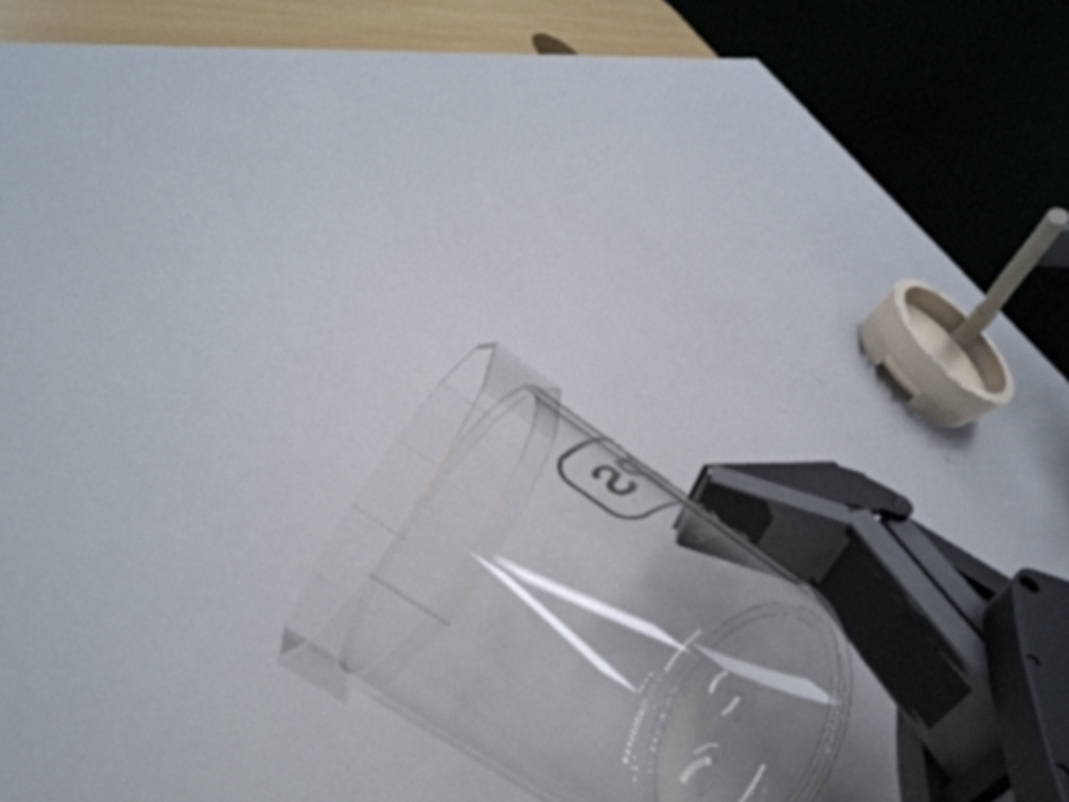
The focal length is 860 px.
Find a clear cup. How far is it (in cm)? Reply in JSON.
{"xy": [667, 618], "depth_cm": 15.4}
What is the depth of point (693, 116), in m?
0.537
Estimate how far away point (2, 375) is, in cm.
18.8
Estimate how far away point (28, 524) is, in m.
0.172
